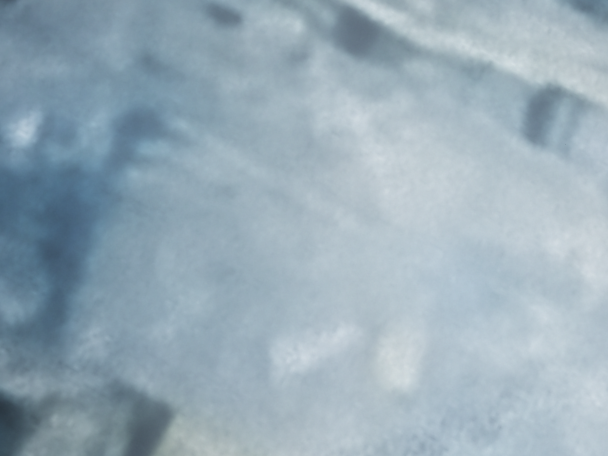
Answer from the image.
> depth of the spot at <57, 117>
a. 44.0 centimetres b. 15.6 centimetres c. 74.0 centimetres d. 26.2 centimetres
b
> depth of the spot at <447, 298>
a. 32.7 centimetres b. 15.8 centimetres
b
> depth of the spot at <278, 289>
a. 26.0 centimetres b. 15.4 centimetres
b
